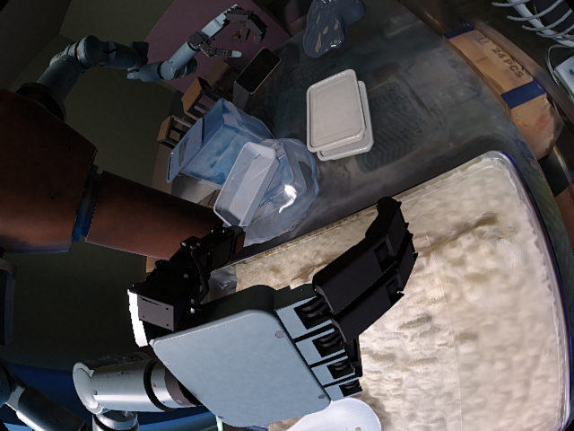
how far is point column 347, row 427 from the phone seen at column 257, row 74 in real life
About 822 mm.
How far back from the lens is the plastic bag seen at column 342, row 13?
About 453 mm.
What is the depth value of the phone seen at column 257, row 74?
About 634 mm.
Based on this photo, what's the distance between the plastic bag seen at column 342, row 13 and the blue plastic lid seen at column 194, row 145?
About 499 mm.
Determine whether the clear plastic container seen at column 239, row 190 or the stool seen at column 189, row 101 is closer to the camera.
The clear plastic container.
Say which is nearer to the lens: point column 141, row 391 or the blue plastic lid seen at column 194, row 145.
Point column 141, row 391.
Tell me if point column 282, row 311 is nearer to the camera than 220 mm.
Yep.
